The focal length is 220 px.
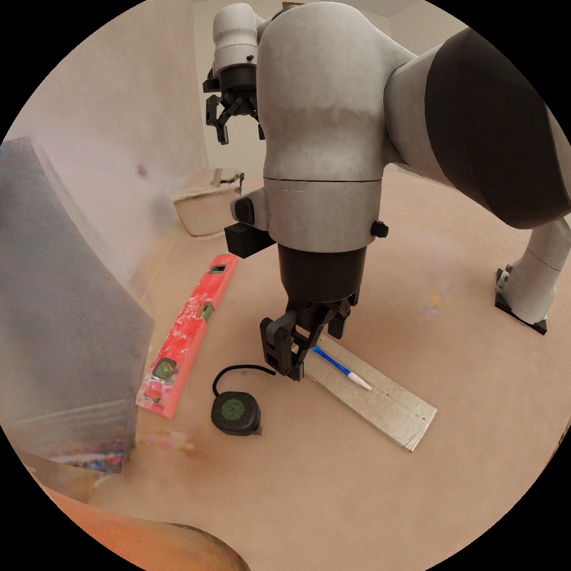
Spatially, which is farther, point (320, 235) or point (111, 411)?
point (111, 411)

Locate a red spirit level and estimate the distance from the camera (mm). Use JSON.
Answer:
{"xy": [211, 293], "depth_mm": 439}

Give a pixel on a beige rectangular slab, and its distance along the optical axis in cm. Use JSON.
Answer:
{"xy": [391, 409], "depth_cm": 23.1}

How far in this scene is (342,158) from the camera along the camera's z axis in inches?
4.12

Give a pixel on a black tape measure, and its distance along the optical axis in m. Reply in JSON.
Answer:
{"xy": [226, 415], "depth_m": 0.227}

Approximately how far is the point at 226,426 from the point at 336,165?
274 mm

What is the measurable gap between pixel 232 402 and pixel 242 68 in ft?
1.767

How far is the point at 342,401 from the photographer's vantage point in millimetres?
255

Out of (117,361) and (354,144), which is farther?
(117,361)

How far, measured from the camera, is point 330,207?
4.70 inches

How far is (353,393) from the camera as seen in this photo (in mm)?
261

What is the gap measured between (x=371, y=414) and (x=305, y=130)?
0.983ft

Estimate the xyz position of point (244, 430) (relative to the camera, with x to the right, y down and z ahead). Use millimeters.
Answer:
(-48, 169, 214)

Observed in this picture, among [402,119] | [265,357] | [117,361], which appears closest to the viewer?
[402,119]

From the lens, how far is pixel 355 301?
0.265m

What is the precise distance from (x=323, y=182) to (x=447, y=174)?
6.8 centimetres

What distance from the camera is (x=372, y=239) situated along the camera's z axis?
14.4 centimetres

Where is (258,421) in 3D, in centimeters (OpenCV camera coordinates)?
(-3.4, 16.8, 23.4)

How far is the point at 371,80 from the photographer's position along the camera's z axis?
0.257ft

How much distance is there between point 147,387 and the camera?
0.852 feet
